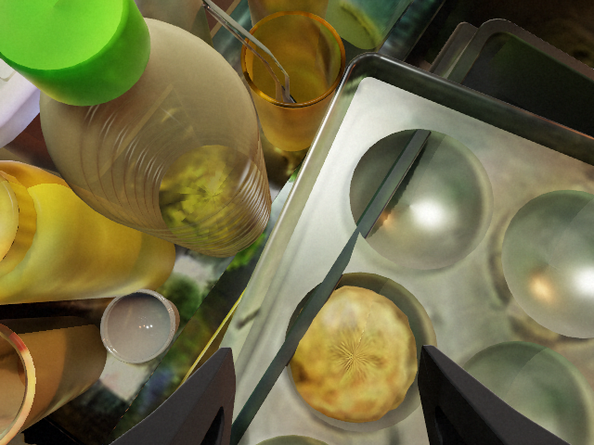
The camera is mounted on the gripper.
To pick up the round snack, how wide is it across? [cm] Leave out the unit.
4.8
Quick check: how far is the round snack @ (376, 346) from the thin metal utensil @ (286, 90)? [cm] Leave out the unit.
18.9
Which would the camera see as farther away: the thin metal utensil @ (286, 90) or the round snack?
thin metal utensil
